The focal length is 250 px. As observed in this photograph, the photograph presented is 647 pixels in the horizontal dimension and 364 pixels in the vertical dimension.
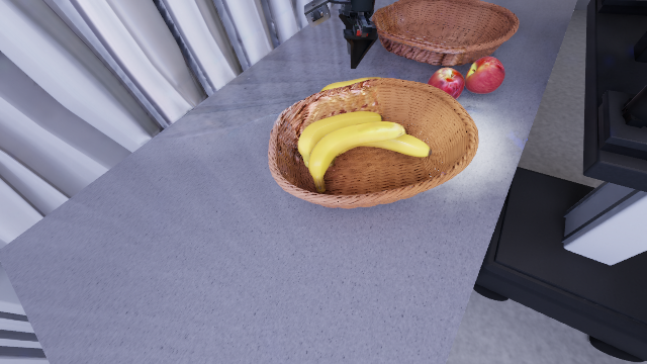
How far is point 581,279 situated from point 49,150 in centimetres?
147.0

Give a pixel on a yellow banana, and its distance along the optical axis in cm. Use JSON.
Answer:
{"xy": [331, 141], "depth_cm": 45.5}

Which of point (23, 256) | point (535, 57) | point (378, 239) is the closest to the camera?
point (378, 239)

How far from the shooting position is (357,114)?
53.0cm

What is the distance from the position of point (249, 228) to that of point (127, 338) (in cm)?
22.9

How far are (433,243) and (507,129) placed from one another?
0.306m

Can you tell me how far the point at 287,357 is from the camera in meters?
0.331

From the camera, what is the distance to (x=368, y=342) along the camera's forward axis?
32.9 centimetres

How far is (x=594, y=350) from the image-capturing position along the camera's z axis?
89.4cm

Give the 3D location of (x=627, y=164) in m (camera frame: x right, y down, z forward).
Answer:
(0.429, -0.025, 0.356)

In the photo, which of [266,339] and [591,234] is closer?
[266,339]

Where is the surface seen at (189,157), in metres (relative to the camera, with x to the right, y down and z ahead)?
(-0.313, -0.058, 0.589)

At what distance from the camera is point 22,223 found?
523mm

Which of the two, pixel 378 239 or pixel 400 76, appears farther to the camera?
pixel 400 76

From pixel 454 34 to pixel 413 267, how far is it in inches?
28.10

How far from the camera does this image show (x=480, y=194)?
17.02 inches

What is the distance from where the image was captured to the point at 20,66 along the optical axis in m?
0.454

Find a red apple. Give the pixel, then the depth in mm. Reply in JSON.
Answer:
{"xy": [481, 69], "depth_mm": 531}

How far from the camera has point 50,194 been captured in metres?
0.546
